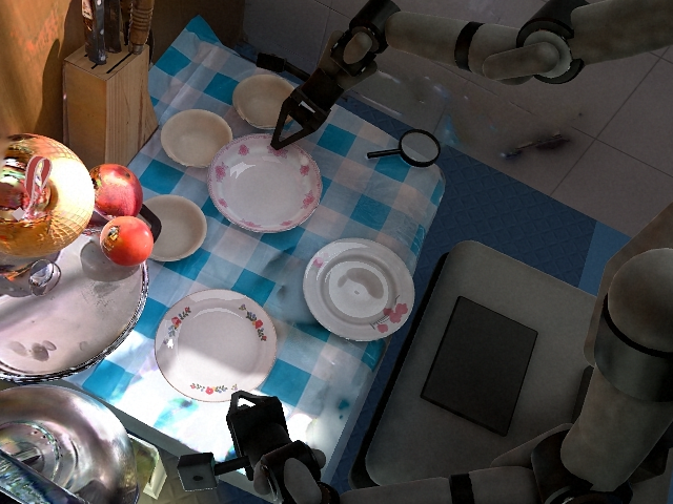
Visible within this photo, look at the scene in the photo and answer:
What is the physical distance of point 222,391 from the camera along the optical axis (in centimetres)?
100.2

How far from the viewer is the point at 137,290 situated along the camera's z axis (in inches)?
38.34

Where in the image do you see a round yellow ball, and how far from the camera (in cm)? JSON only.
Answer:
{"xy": [29, 191], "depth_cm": 84.5}

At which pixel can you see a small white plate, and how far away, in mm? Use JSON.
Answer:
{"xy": [226, 341], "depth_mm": 1043}

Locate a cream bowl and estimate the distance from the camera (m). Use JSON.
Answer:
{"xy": [200, 143], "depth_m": 1.196}

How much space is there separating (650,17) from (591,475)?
1.537ft

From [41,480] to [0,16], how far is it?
50.8cm

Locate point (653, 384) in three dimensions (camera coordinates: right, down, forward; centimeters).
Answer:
(24.7, 10.4, 55.2)

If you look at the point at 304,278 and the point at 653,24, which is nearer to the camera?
the point at 653,24

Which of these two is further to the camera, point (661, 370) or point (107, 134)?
point (107, 134)

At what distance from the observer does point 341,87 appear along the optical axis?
1.11 m

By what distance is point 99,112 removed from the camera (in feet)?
3.34

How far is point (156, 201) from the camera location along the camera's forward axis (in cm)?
109.3

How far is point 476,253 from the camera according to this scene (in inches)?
50.06

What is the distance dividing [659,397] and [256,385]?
0.58 metres

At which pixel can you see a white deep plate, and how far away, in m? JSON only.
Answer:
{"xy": [285, 196], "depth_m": 1.144}

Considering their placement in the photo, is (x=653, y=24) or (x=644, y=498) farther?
(x=644, y=498)

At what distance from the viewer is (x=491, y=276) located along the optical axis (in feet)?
4.11

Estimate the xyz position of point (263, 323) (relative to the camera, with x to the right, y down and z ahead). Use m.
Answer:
(-0.108, 0.106, 1.057)

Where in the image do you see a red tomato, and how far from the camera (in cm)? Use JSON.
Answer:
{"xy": [136, 247], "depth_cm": 94.4}

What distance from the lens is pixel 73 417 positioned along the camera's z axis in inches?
33.79

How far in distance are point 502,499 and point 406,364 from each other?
457 millimetres

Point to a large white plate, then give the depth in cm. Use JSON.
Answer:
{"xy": [354, 301], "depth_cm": 110.7}
